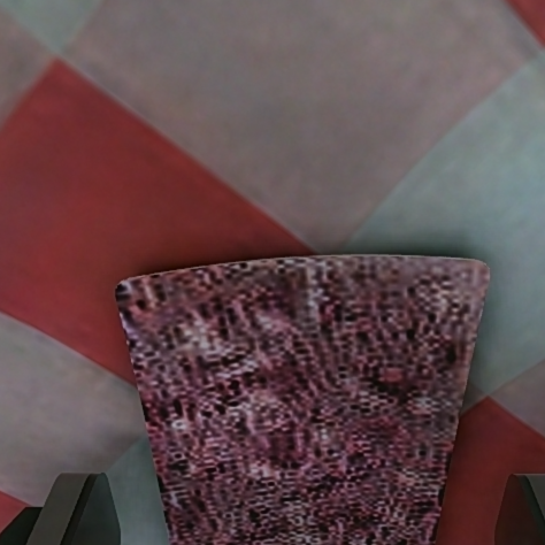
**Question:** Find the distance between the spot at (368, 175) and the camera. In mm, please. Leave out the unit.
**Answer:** 87

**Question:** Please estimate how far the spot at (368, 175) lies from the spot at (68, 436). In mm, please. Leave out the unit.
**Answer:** 75

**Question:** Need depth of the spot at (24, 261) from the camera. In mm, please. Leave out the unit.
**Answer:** 97

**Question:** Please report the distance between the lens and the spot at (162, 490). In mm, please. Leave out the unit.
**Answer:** 117

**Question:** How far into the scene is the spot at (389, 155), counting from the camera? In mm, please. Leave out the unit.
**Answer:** 85

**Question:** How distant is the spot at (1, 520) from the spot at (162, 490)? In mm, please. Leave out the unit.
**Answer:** 39

